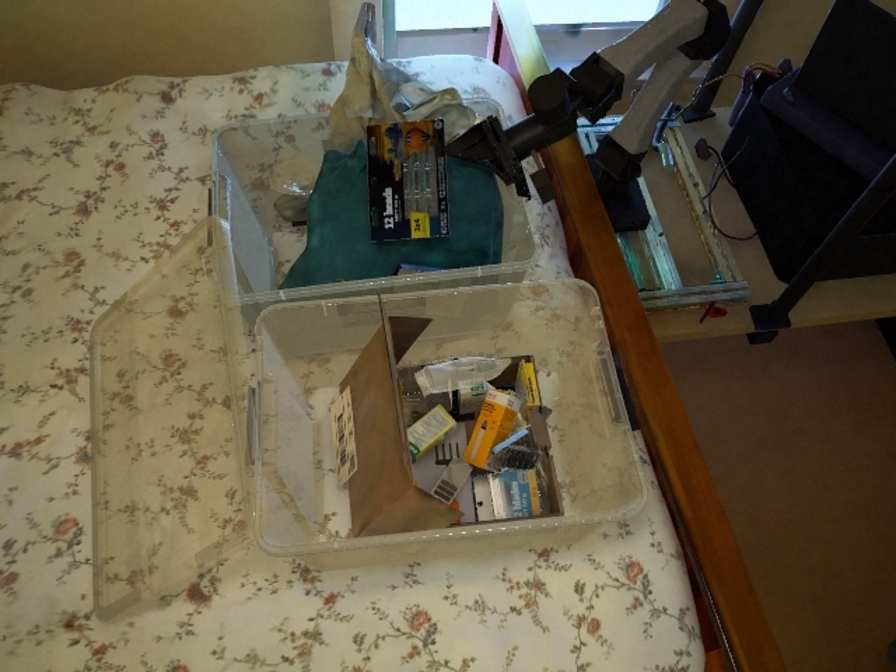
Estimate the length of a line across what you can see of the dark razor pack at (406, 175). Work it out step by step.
Physical size ≈ 19.9 cm
Edges: (404, 121), (410, 239)
Size in pixels = √((410 - 404)² + (239 - 121)²) = 118 px
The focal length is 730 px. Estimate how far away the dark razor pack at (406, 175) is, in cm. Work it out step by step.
Distance from the camera = focal length × physical size / size in pixels = 730 × 19.9 / 118 = 123.1 cm
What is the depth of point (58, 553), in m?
1.178
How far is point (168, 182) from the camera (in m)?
1.571
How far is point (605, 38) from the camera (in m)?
2.153
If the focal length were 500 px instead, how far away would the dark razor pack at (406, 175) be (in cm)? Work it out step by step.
Distance from the camera = focal length × physical size / size in pixels = 500 × 19.9 / 118 = 84.3 cm
